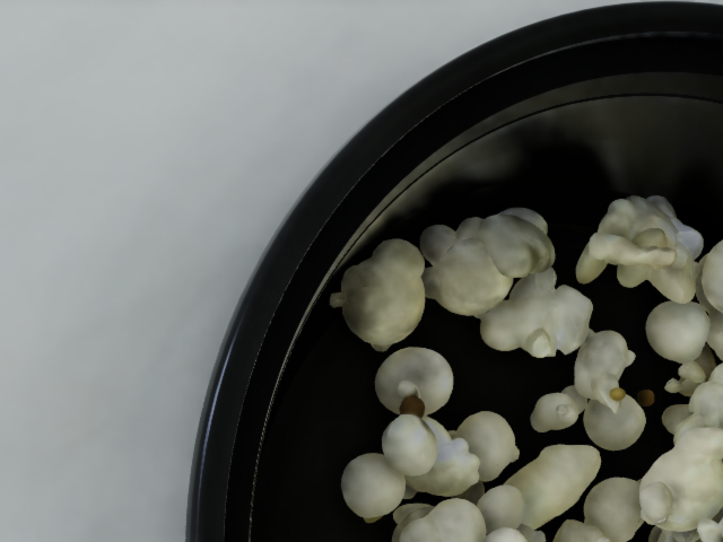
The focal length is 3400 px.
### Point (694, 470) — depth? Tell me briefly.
57.9 cm.

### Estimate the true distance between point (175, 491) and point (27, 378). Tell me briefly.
3.2 cm

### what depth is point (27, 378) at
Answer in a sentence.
I'd estimate 56.3 cm.

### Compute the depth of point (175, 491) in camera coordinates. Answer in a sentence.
Point (175, 491) sits about 57.2 cm away.

